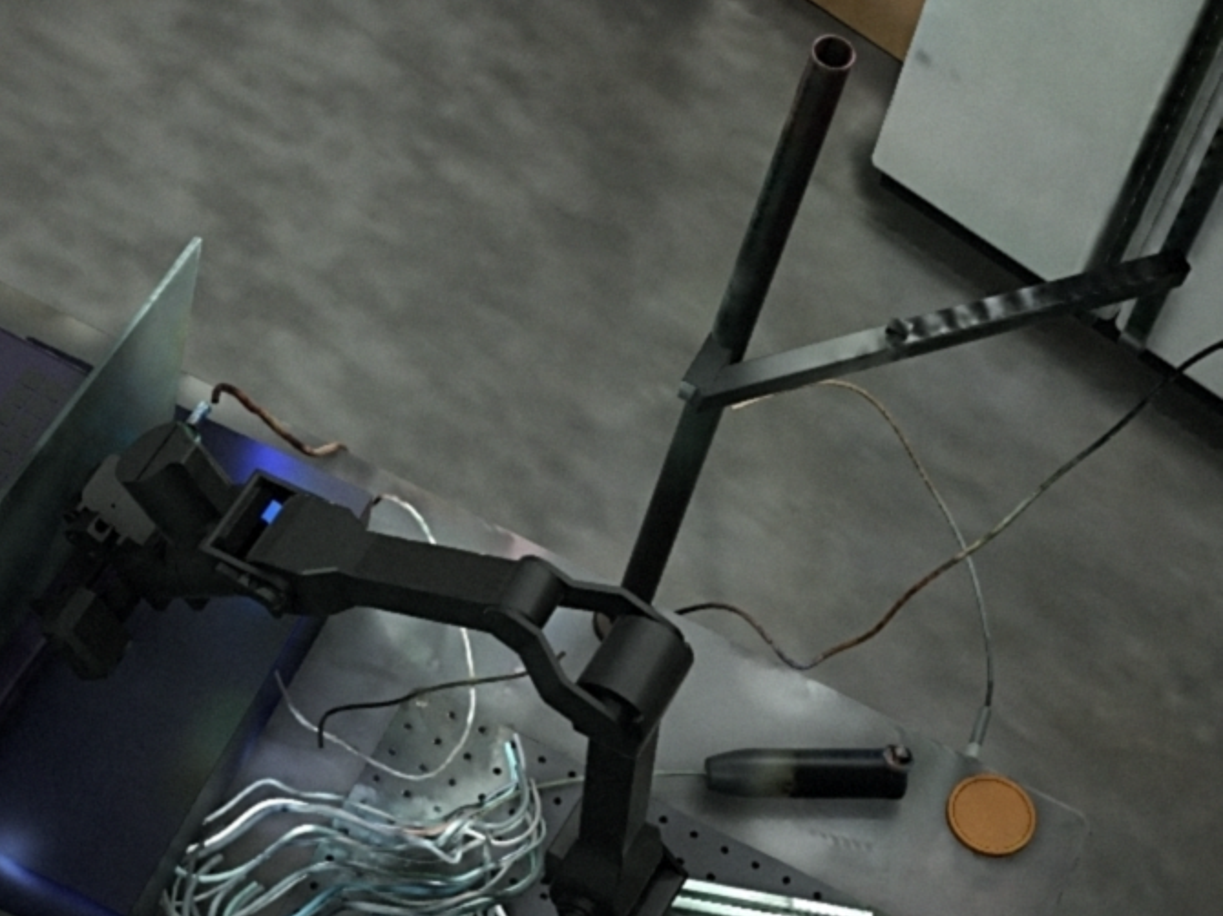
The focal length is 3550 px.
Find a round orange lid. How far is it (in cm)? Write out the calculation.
Position in the image: (1001, 827)
Endpoints: (952, 790), (1029, 841)
Size in the image = √((1029 - 952)² + (841 - 790)²) = 92 px
True size ≈ 6.8 cm
Distance from the camera = focal length × true size / size in the image = 3550 × 6.8 / 92 = 262.4 cm
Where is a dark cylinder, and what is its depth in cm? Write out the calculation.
Position in the image: (743, 781)
Endpoints: (706, 772), (908, 772)
Size in the image = 908 - 706 = 202 px
True size ≈ 15.2 cm
Distance from the camera = focal length × true size / size in the image = 3550 × 15.2 / 202 = 267.1 cm
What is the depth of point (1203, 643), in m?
3.771
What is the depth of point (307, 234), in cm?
399.2
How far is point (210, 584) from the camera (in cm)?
242.0
